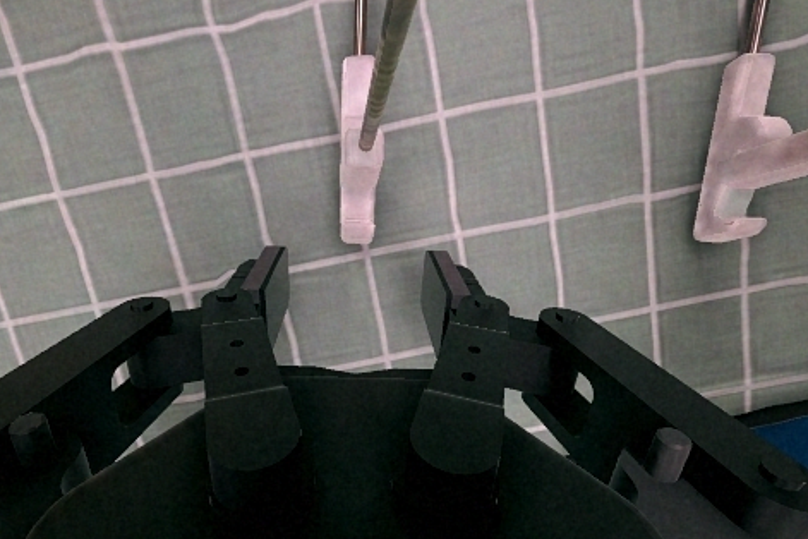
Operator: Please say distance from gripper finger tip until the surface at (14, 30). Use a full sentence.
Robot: From the fingertips, the distance to the surface at (14, 30) comes to 159 millimeters.
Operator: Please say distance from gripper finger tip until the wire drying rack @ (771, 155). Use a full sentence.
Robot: From the fingertips, the distance to the wire drying rack @ (771, 155) comes to 145 millimeters.
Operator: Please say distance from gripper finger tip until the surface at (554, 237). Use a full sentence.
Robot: From the fingertips, the distance to the surface at (554, 237) comes to 90 millimeters.
